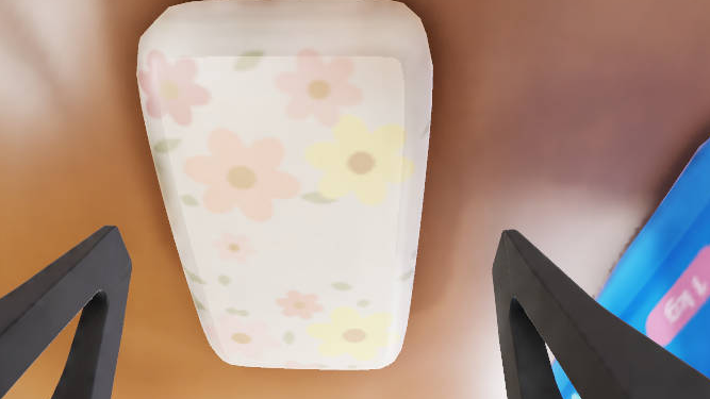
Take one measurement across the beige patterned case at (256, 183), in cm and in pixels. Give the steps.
Actual span: about 5.6 cm
Edges: (159, 183), (424, 183)
Span in the image = 424 - 159 = 265 px
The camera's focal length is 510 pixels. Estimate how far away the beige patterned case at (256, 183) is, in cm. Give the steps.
Depth = focal length * actual span / span in the image = 510 * 5.6 / 265 = 10.8 cm
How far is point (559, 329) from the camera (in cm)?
7.5
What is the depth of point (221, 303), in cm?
12.3
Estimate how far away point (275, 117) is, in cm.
9.5
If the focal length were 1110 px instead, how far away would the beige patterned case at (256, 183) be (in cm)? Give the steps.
Depth = focal length * actual span / span in the image = 1110 * 5.6 / 265 = 23.5 cm
